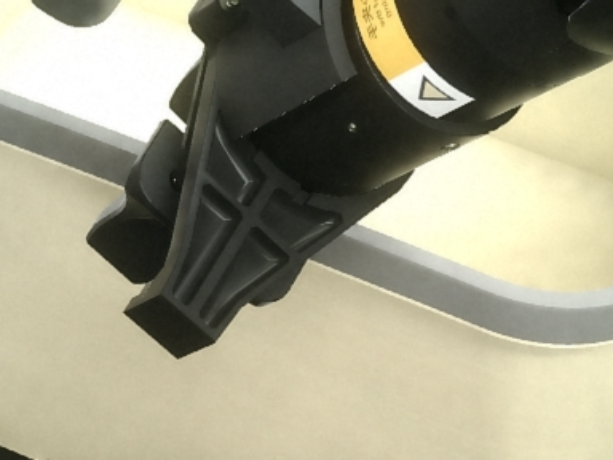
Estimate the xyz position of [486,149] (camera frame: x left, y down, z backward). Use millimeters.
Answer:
(-71, -32, -1049)

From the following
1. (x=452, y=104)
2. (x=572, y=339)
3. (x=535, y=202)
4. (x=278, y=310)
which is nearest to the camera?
(x=452, y=104)

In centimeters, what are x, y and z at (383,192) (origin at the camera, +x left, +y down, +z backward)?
(-2.0, -1.0, -70.1)

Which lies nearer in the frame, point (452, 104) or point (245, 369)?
point (452, 104)

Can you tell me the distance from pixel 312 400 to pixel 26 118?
0.434 ft

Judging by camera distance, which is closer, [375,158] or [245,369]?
[375,158]

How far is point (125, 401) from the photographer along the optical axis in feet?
2.936

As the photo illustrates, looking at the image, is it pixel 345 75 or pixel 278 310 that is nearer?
pixel 345 75

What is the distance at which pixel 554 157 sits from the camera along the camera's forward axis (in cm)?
104.0

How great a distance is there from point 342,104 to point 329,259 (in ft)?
0.384

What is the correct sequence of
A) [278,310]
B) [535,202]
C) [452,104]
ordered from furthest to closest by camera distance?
[535,202]
[278,310]
[452,104]

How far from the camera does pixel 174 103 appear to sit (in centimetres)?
77.8

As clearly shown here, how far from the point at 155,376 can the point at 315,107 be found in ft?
0.756

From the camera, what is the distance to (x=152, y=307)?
65.9cm

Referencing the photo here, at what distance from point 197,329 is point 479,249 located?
371mm

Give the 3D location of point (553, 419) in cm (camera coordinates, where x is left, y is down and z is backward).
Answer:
(-7.3, 5.6, -78.7)

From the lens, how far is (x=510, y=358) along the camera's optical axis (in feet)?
2.512

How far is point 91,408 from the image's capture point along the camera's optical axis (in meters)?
0.909

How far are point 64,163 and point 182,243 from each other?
135 millimetres

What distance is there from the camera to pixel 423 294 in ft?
2.477

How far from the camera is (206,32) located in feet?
2.246

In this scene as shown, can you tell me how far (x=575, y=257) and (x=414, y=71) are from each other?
39.3 centimetres

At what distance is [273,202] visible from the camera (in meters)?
0.686
